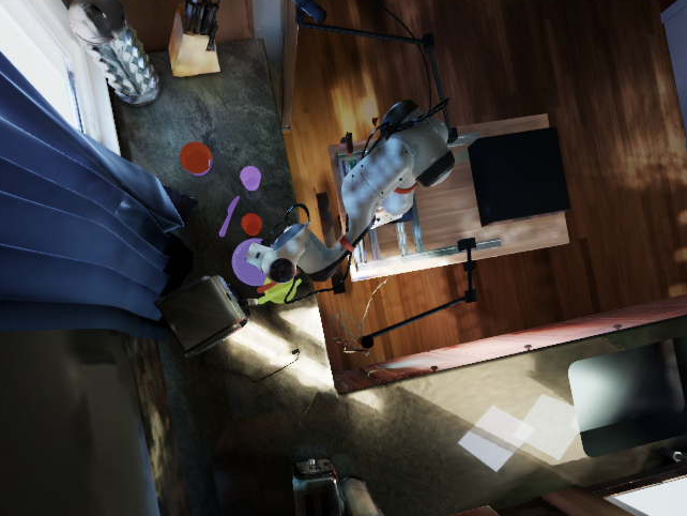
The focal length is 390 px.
Q1. I need to know: is the toaster at [317, 487] over 6 feet from the camera?
A1. Nope.

Q2. Need depth of the tall silver cylinder at [98, 27] from the camera. Tell me briefly.
A2. Somewhere near 4.0 feet.

Q3. Is the countertop appliance at [204, 308] more distant from the camera than 1.5 feet?
A3. Yep.

Q4. I'd like the distance from the camera to the wooden knife block at [188, 36]. Tell me briefly.
A4. Depth: 4.6 feet.

Q5. Say the depth of the surface at [48, 187]. Tell me briefly.
A5. About 2.4 feet from the camera.

